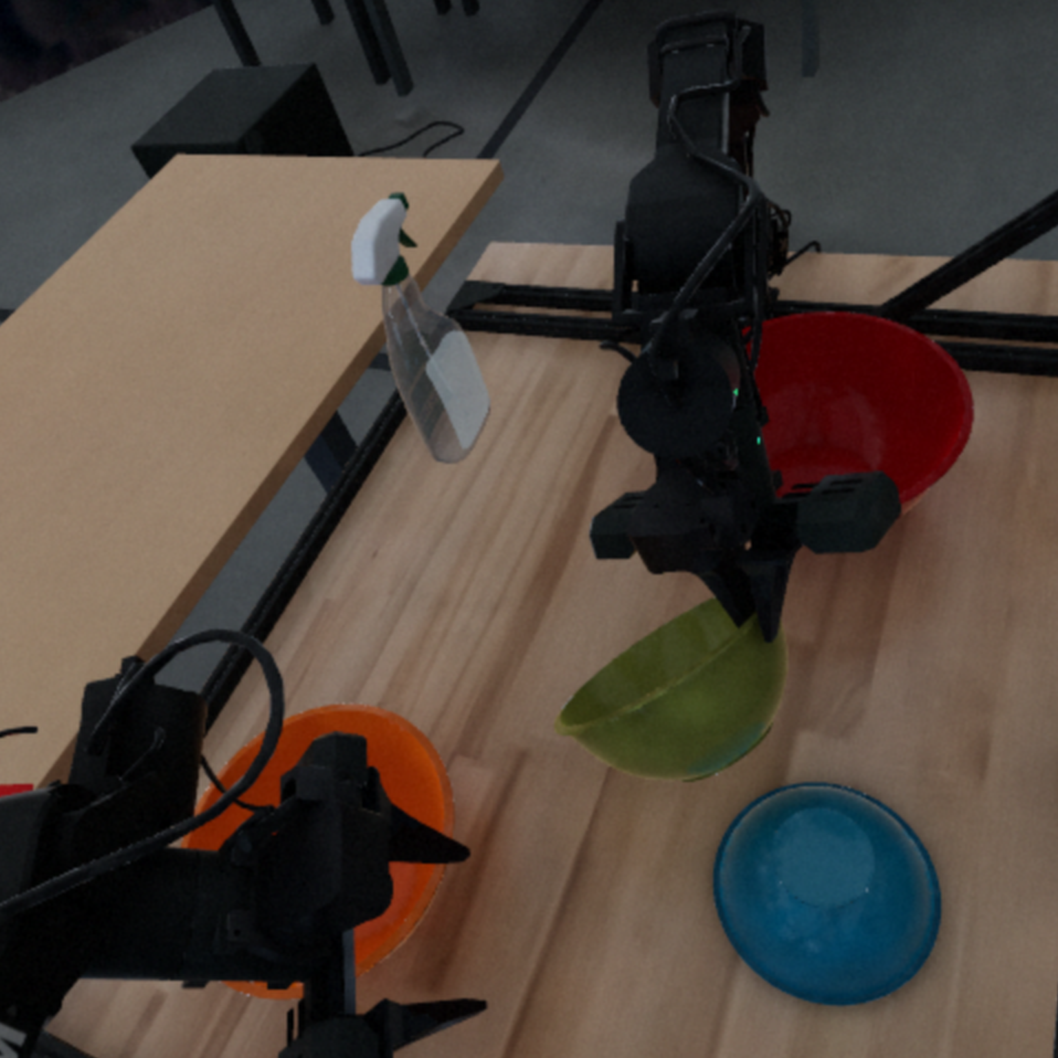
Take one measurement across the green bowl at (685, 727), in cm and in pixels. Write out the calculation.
Physical size ~ 14.8 cm
Opposite edges: (600, 759), (786, 635)
Apparent size = sqrt((786 - 600)**2 + (759 - 635)**2) = 224 px
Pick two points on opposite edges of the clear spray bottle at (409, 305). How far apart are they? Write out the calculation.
Physical size ~ 28.4 cm
Opposite edges: (371, 209), (469, 454)
Apparent size = sqrt((469 - 371)**2 + (454 - 209)**2) = 264 px
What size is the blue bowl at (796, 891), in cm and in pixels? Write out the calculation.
Physical size ~ 15.7 cm
Opposite edges: (713, 893), (940, 893)
Apparent size = 940 - 713 = 227 px
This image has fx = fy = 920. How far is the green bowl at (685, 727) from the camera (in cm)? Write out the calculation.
Distance from the camera = focal length * physical size / apparent size = 920 * 14.8 / 224 = 60.8 cm
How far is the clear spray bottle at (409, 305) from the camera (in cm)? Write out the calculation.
Distance from the camera = focal length * physical size / apparent size = 920 * 28.4 / 264 = 99.0 cm
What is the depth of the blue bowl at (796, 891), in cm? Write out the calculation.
Distance from the camera = focal length * physical size / apparent size = 920 * 15.7 / 227 = 63.6 cm
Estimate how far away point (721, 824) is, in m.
0.712
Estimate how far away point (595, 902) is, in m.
0.699
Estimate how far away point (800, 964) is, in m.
0.610
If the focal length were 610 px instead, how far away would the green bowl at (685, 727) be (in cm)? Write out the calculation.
Distance from the camera = focal length * physical size / apparent size = 610 * 14.8 / 224 = 40.3 cm
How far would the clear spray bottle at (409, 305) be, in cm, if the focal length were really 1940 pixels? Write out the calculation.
Distance from the camera = focal length * physical size / apparent size = 1940 * 28.4 / 264 = 208.7 cm
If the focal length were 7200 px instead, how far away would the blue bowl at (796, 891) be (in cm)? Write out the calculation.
Distance from the camera = focal length * physical size / apparent size = 7200 * 15.7 / 227 = 498.0 cm
